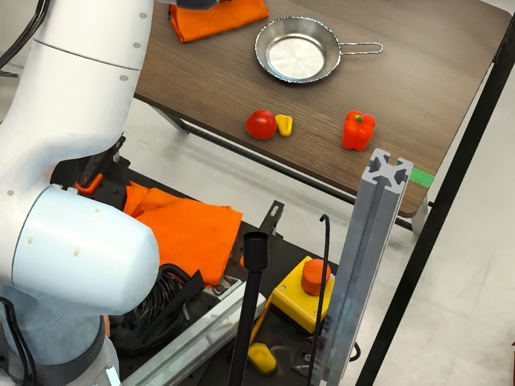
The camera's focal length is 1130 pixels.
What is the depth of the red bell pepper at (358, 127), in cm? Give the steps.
Physical size ≈ 5.7 cm
Edge pixels: (353, 148), (362, 113)
Size in the image = √((362 - 353)² + (148 - 113)²) = 36 px
Depth = focal length × physical size / size in the image = 1130 × 5.7 / 36 = 178.9 cm
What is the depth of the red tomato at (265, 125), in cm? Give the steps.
Physical size ≈ 4.5 cm
Edge pixels: (248, 117), (275, 131)
Size in the image = √((275 - 248)² + (131 - 117)²) = 30 px
Depth = focal length × physical size / size in the image = 1130 × 4.5 / 30 = 169.5 cm
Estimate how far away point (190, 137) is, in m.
2.57
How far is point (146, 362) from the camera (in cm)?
148.6
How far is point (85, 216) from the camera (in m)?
1.10
